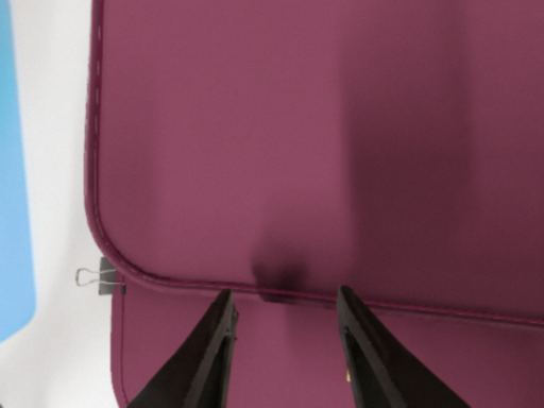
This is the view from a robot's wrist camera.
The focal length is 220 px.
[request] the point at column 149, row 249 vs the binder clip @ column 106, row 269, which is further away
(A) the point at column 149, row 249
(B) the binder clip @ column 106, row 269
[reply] (B)
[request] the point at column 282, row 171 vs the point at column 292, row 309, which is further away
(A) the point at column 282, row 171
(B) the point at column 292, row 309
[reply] (B)
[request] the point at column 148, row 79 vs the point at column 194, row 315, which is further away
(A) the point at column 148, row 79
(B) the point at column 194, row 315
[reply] (B)
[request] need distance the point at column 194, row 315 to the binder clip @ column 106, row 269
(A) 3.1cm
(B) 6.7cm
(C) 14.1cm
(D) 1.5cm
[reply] (B)
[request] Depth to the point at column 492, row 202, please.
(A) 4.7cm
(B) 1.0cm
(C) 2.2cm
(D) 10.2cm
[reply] (D)
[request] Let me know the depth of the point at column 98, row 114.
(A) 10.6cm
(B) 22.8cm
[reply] (A)
